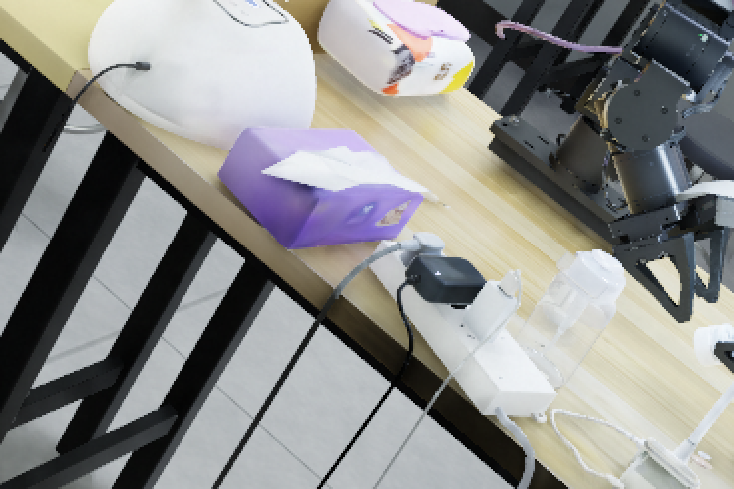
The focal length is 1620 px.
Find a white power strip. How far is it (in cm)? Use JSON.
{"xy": [487, 378], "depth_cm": 126.8}
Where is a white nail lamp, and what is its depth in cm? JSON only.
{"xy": [256, 52], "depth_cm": 142.9}
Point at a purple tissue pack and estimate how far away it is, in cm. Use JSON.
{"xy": [296, 194], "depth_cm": 132.4}
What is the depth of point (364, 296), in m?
1.34
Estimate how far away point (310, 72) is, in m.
1.49
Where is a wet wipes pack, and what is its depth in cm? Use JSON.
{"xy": [427, 38], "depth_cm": 170.7}
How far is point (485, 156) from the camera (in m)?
1.74
